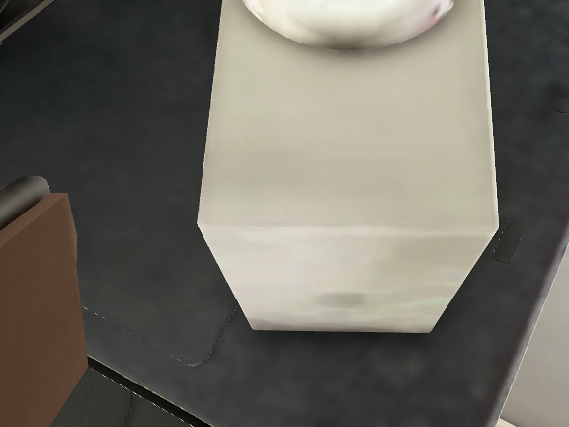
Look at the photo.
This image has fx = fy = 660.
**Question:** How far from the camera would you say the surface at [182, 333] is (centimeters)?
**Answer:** 17.3 centimeters

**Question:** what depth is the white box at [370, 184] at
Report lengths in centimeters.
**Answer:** 10.3 centimeters

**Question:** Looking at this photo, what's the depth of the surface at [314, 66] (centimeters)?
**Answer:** 11.2 centimeters

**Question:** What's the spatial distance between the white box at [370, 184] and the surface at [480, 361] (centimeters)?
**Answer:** 8.4 centimeters

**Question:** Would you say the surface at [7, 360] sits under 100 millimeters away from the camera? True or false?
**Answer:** true

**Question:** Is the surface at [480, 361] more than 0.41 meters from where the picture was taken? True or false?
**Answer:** false

